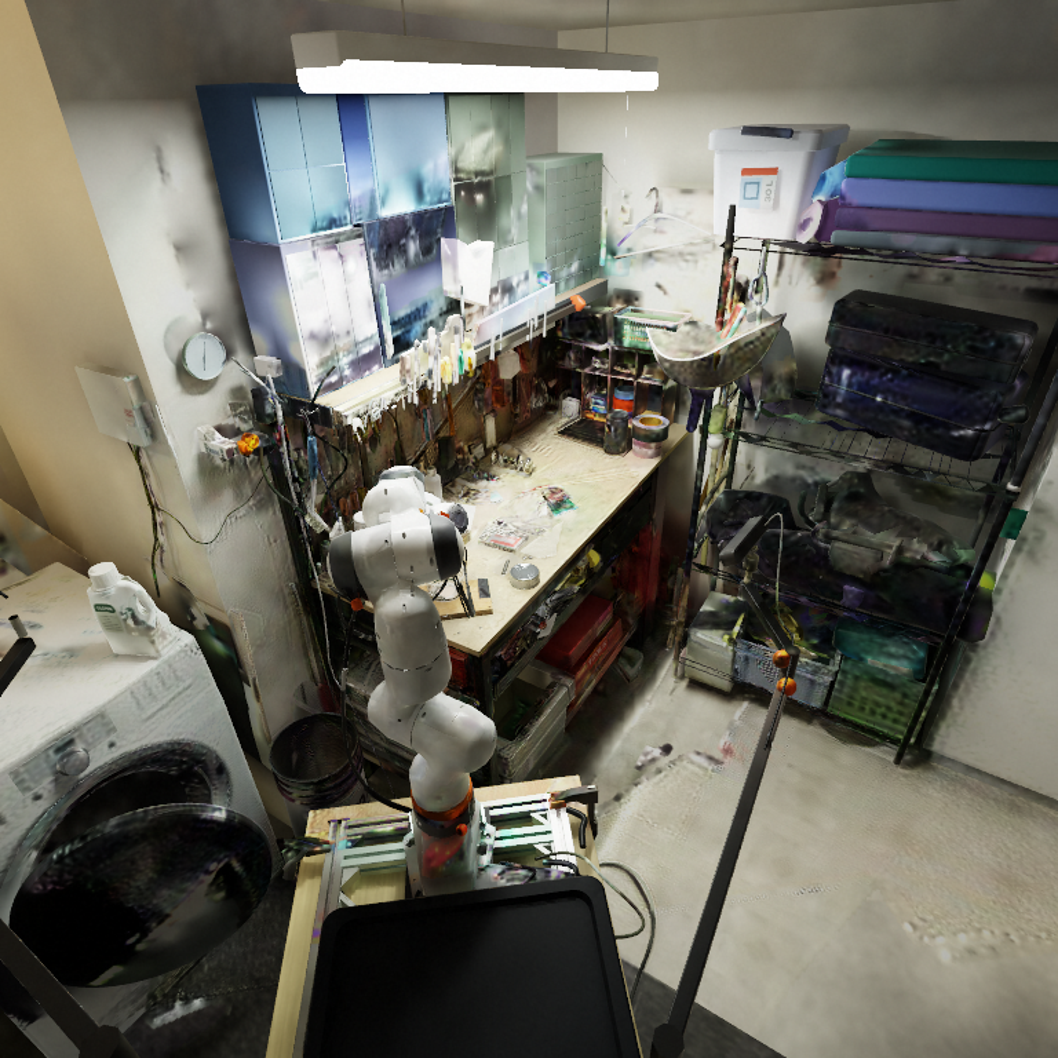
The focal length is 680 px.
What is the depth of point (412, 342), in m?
1.846
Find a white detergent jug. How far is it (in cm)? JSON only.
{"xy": [127, 634], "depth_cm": 159.2}
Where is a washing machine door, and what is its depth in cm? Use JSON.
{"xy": [115, 911], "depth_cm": 147.5}
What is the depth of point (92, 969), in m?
1.528
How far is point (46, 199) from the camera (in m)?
1.344
